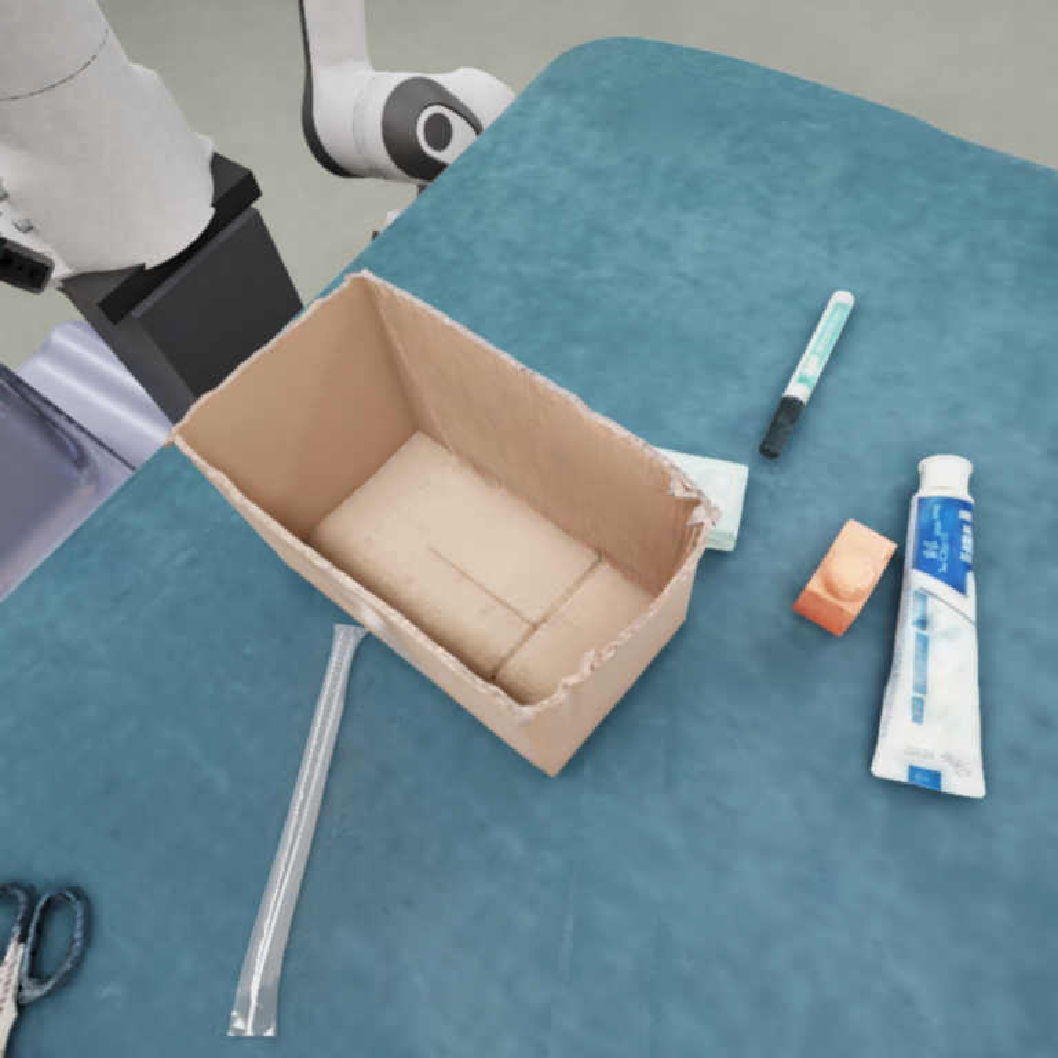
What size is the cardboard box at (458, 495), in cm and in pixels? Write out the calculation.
Real span ≈ 25.8 cm
Endpoints: (270, 342), (655, 655)
Span in pixels = √((655 − 270)² + (655 − 342)²) = 496 px
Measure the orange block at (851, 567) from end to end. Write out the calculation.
Real span ≈ 6.4 cm
Endpoints: (817, 623), (874, 531)
Span in pixels = √((874 − 817)² + (623 − 531)²) = 108 px
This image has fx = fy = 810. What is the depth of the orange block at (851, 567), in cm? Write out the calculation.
Depth = focal length × real span / span in pixels = 810 × 6.4 / 108 = 48.0 cm
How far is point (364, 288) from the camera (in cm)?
43.6
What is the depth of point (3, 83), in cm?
51.1
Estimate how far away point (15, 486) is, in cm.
67.9
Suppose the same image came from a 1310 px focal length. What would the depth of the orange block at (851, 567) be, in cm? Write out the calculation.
Depth = focal length × real span / span in pixels = 1310 × 6.4 / 108 = 77.6 cm
